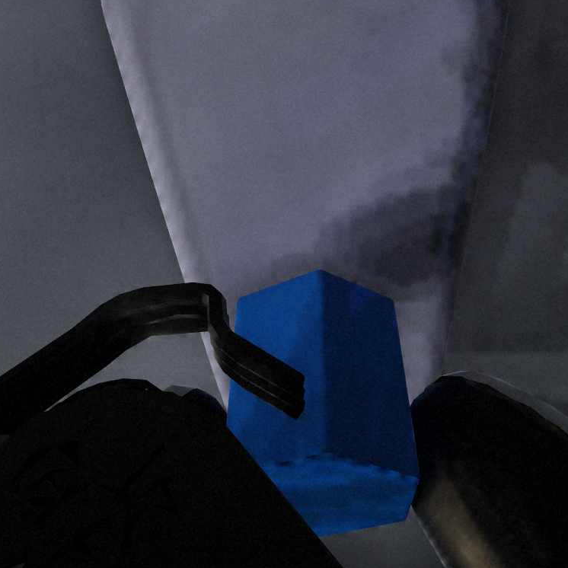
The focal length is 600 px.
Q: Which is closer: the spot at (435,246), the spot at (394,117)? Use a full sentence.
A: Between the spot at (435,246) and the spot at (394,117), the one that comes first in depth is the spot at (394,117).
Q: For the spot at (41,183) and the spot at (123,366), whose distance to the camera is larger? Use a full sentence.
A: Of the pair the spot at (41,183) and the spot at (123,366), the one farther out is the spot at (123,366).
Q: Give the depth of the spot at (541,174) relative to the camera. Use a full sentence.
A: The camera sees the spot at (541,174) at a depth of 160mm.
Q: If I drew a straight line from the spot at (394,117) to the spot at (435,246), how long would it be? Tell me briefly.
A: The spot at (394,117) and the spot at (435,246) are 34mm apart.
Q: Guess how far the spot at (30,54) is from the lens. Use a full sentence.
A: From where the picture was taken, the spot at (30,54) is about 135mm away.
Q: How far do you reckon the spot at (41,183) is from the spot at (30,54)? Use a full sentence.
A: The direct distance between the spot at (41,183) and the spot at (30,54) works out to 38mm.
Q: Report the point-to-point distance between the spot at (541,174) and the spot at (123,366). Use a full sentence.
A: The vector from the spot at (541,174) to the spot at (123,366) has a length of 159mm.
